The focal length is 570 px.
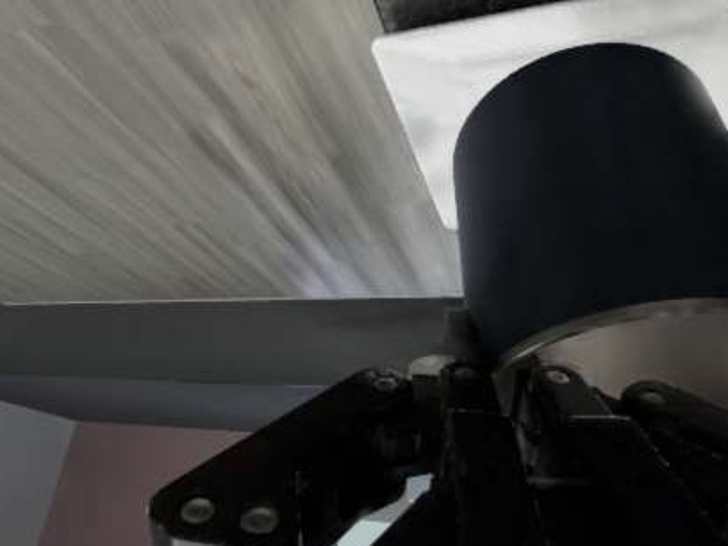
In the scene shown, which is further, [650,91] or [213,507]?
[650,91]

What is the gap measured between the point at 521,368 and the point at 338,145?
1.75 m

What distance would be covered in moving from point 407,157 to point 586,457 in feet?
5.92

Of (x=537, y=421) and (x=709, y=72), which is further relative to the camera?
(x=709, y=72)

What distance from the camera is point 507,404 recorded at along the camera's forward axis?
143 millimetres

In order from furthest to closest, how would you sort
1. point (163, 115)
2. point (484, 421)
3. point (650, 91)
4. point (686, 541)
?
1. point (163, 115)
2. point (650, 91)
3. point (484, 421)
4. point (686, 541)

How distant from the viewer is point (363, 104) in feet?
5.38

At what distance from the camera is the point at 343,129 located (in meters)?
1.75

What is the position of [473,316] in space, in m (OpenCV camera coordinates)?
(0.031, 0.012, 0.160)

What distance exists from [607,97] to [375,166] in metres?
1.78

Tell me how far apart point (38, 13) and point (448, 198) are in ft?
5.00

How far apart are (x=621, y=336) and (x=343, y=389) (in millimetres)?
131

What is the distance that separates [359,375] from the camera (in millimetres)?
124

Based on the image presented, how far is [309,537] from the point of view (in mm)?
106

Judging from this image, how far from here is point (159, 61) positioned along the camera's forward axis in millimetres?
1576

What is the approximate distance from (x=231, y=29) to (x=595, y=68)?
4.744ft

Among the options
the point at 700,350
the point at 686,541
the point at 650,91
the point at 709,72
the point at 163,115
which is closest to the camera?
the point at 686,541

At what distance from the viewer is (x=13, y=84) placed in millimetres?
1737

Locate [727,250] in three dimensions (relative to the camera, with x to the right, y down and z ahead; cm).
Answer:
(8.0, -0.5, 12.5)

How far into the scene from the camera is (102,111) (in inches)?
71.17

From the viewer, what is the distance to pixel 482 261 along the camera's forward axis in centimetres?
16.0

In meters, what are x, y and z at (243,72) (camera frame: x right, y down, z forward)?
(-0.330, -0.551, 1.577)

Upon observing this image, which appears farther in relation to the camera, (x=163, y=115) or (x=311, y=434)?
(x=163, y=115)
